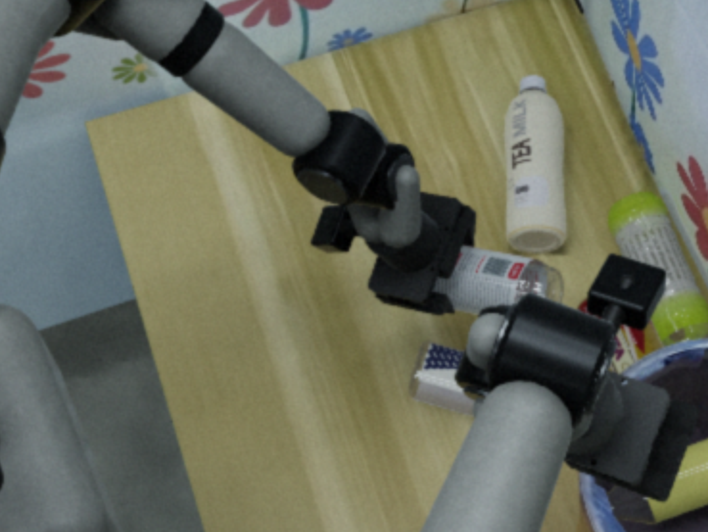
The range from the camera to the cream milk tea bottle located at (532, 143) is 1.74 metres.
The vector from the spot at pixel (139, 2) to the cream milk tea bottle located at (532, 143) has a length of 0.64 metres.
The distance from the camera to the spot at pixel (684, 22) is 1.50 metres.
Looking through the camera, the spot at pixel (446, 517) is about 0.84 metres away.
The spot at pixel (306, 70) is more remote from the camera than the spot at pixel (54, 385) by 0.80 metres.
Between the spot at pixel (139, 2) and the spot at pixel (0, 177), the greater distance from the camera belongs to the spot at pixel (0, 177).
